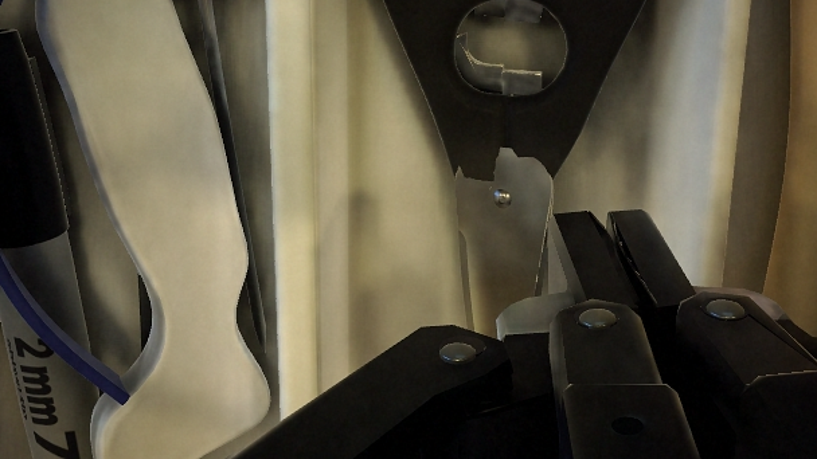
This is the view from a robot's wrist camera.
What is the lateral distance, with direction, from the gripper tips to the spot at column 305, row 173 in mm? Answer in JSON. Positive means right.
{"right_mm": -54}
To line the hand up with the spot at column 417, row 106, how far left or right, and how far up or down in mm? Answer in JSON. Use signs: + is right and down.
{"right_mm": -29, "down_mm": -2}
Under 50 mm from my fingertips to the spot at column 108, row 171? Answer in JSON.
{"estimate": false}
